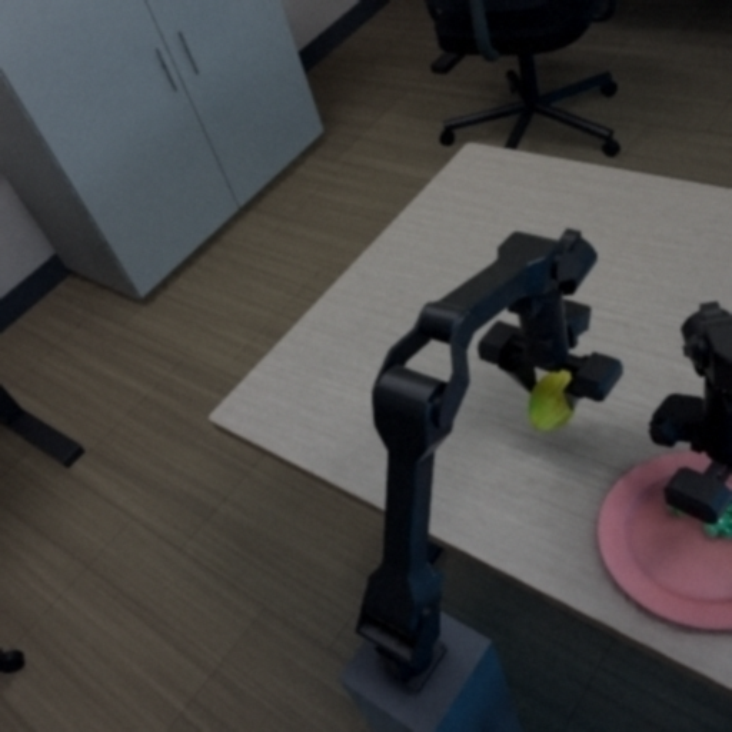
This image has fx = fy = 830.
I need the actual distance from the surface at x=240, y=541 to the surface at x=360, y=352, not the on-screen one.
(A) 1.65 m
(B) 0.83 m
(B)
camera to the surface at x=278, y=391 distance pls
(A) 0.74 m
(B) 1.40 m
(B)
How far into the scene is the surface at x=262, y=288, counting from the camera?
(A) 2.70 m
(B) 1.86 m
(A)
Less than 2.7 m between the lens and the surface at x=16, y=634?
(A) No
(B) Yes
(B)
